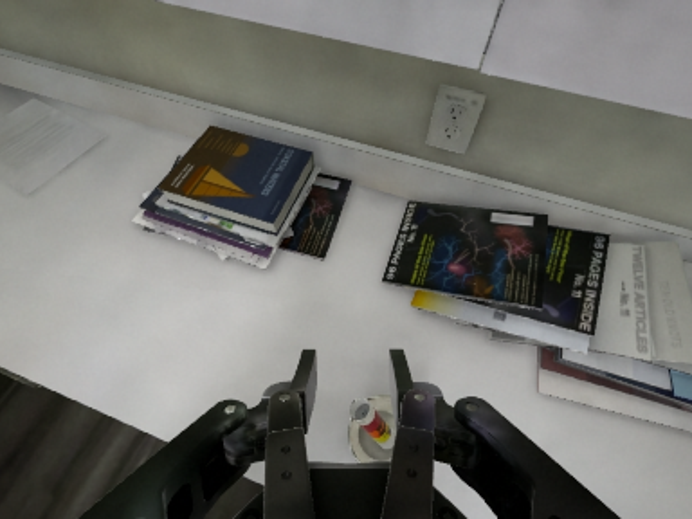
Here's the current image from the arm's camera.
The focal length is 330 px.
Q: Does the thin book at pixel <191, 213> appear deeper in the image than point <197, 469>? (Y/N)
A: Y.
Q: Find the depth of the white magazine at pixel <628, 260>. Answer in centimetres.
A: Approx. 54.1 centimetres.
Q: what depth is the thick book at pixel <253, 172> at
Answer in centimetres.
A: Approx. 66.7 centimetres.
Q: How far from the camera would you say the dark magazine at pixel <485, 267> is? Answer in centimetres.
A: Approx. 58.5 centimetres.
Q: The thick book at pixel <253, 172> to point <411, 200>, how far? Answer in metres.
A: Approx. 0.336 metres.
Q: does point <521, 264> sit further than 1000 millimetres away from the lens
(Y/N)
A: N.
